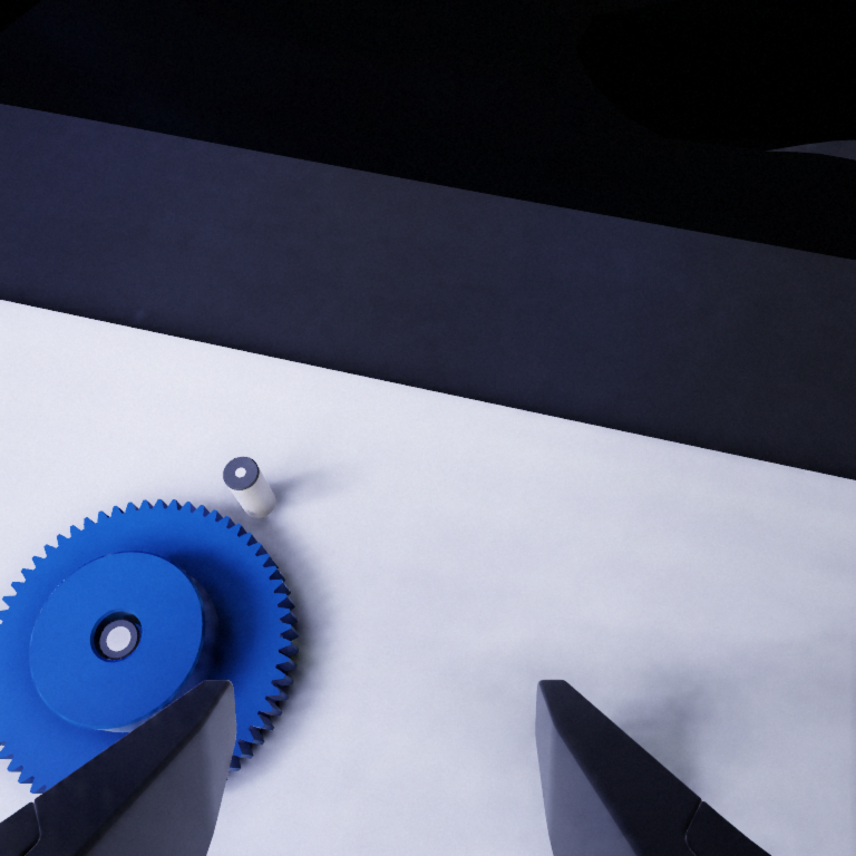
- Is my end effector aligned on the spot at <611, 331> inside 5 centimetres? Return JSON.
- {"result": false}
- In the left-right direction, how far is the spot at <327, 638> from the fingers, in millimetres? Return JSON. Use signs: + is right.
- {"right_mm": -15}
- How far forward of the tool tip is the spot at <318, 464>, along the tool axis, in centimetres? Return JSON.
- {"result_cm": 7.0}
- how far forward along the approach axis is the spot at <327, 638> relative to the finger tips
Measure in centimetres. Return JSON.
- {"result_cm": 4.4}
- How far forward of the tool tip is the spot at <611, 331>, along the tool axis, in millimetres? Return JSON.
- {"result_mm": 102}
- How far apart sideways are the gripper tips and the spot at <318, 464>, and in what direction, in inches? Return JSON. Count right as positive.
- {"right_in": -0.8}
